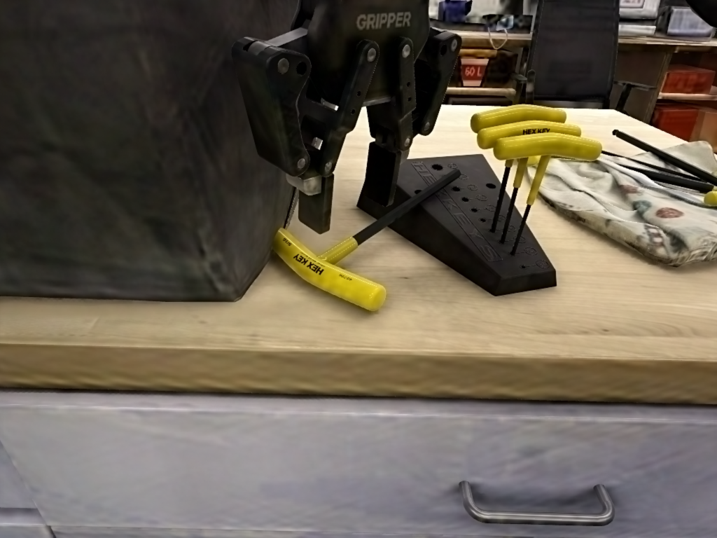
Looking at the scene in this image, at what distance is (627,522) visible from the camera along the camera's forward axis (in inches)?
14.44

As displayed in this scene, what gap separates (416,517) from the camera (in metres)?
0.37

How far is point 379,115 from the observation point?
0.27m

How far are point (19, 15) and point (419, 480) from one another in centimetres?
38.1

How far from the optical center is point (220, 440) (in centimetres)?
32.1

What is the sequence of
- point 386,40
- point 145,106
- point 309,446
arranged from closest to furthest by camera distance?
point 386,40
point 145,106
point 309,446

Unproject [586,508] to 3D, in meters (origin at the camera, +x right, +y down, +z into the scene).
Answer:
(0.178, 0.187, 0.358)

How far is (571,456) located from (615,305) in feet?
0.37

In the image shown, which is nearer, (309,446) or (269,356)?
(269,356)

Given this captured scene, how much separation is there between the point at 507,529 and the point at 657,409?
0.15m

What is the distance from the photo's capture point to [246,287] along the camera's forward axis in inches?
13.53

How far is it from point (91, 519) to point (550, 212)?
510 mm

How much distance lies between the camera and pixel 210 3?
27.2 centimetres

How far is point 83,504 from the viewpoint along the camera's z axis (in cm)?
36.1

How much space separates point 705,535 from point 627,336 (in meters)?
0.21

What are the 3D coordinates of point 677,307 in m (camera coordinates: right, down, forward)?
(0.236, 0.029, 0.340)

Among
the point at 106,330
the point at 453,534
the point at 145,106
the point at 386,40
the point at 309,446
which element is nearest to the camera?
the point at 386,40

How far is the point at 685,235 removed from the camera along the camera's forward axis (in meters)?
0.39

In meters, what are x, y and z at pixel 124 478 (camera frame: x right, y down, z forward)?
(-0.175, 0.157, 0.344)

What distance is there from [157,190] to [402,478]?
265 millimetres

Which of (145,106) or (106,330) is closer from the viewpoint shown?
(145,106)

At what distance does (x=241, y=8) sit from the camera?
0.29 meters

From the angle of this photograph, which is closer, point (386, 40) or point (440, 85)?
point (386, 40)
